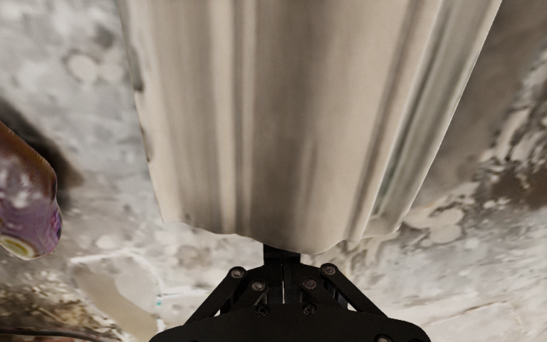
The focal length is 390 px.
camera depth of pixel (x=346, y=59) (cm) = 10.1
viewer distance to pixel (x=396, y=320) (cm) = 12.9
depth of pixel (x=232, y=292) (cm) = 14.5
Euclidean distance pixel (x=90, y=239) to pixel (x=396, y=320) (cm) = 14.7
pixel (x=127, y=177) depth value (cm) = 16.5
